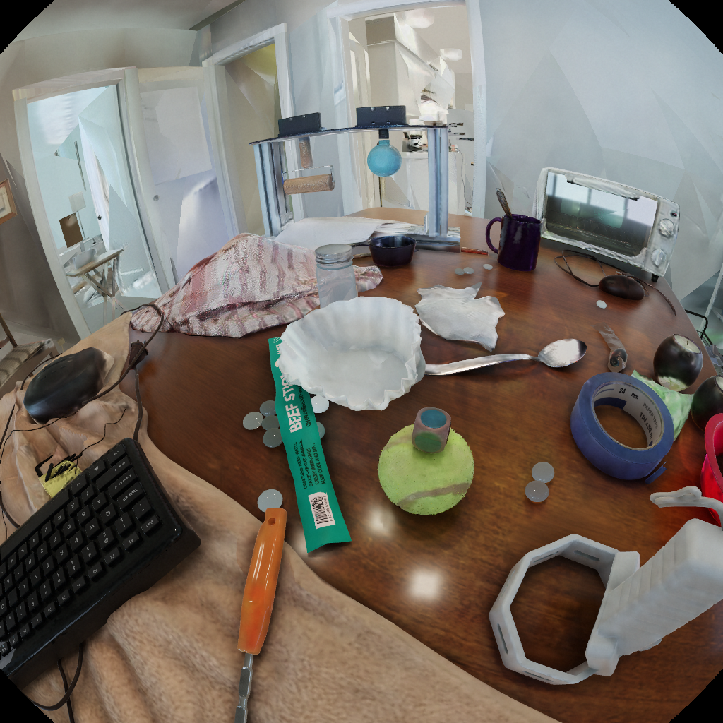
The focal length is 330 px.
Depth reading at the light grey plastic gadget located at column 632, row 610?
7.3 cm
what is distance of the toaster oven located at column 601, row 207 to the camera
53.8 cm
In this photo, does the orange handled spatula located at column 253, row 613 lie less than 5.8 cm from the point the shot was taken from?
no
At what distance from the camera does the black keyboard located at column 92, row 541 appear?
14.7 cm
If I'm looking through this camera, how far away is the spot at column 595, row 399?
26.1 cm
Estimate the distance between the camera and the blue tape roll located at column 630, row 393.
24.9 cm
